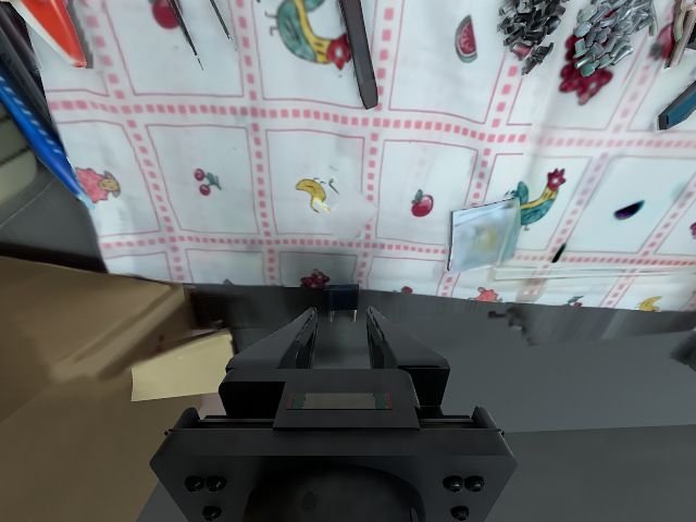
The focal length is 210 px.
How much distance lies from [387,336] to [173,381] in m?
0.159

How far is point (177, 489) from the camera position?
0.210 ft

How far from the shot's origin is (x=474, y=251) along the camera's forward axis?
16.1 cm

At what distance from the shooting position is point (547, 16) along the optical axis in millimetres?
102

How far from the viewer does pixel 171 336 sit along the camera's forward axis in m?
0.180

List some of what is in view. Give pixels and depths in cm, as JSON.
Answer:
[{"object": "translucent flat square", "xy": [476, 227], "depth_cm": 15.3}, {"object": "orange handled paintbrush", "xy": [53, 27], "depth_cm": 10.1}]

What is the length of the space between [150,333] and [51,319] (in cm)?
4.7

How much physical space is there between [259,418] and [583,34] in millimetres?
233

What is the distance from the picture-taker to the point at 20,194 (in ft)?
0.463

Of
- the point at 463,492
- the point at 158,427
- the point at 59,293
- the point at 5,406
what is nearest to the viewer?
the point at 463,492

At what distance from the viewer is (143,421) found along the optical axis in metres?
0.167

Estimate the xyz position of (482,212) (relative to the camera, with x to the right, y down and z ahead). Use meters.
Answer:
(0.095, -0.034, 0.149)

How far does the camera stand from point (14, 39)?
0.108 metres

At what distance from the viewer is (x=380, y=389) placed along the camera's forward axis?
72 millimetres

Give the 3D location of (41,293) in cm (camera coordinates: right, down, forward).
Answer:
(-20.4, 2.1, 14.1)

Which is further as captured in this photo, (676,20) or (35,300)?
(35,300)

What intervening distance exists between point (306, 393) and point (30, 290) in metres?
0.210

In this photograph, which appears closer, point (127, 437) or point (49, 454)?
point (49, 454)
